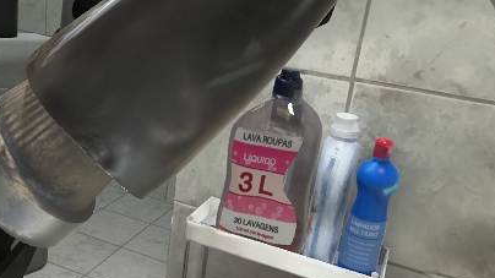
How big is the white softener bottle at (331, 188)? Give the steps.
Real span: about 20.6 cm
Opposite edges: (316, 259), (343, 138)
Apparent span = sqrt((343 - 316)^2 + (259 - 138)^2) = 124 px
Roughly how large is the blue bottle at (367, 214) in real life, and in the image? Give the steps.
Real span: about 18.8 cm
Opposite edges: (353, 271), (382, 160)
Apparent span = sqrt((382 - 353)^2 + (271 - 160)^2) = 115 px
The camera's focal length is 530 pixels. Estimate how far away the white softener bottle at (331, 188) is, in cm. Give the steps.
Depth = focal length * real span / apparent span = 530 * 20.6 / 124 = 88.0 cm
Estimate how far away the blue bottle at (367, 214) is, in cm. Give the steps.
Depth = focal length * real span / apparent span = 530 * 18.8 / 115 = 86.6 cm
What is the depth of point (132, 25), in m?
0.249
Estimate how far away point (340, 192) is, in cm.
83.3
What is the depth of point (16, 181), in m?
0.273
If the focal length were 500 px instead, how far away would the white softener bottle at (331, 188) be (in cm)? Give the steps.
Depth = focal length * real span / apparent span = 500 * 20.6 / 124 = 83.1 cm
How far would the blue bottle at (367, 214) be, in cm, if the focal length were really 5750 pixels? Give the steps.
Depth = focal length * real span / apparent span = 5750 * 18.8 / 115 = 940.0 cm
